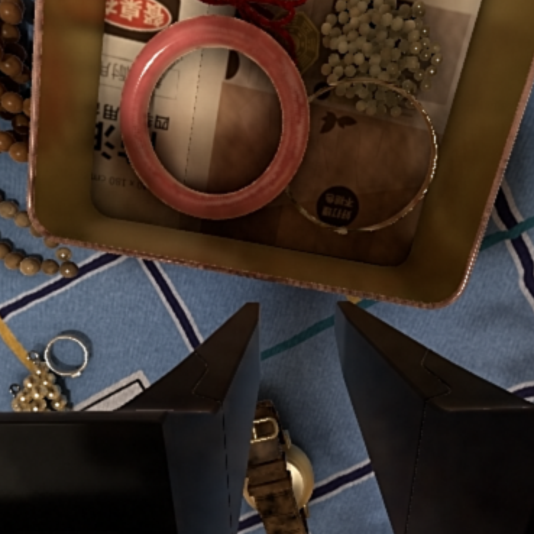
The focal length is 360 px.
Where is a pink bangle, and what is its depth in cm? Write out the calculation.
Location: (240, 31)
Edge pixels: (214, 14), (214, 219)
Apparent size = 219 - 14 = 205 px
Physical size ≈ 7.8 cm
Distance from the camera = focal length * physical size / apparent size = 360 * 7.8 / 205 = 13.7 cm
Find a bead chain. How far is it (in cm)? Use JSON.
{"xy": [385, 68], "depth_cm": 14.7}
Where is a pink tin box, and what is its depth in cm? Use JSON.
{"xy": [68, 107], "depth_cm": 13.4}
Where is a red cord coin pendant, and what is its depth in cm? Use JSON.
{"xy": [295, 35], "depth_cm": 14.9}
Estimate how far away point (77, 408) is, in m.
0.19
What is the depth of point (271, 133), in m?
0.16
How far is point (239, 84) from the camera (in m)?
0.16
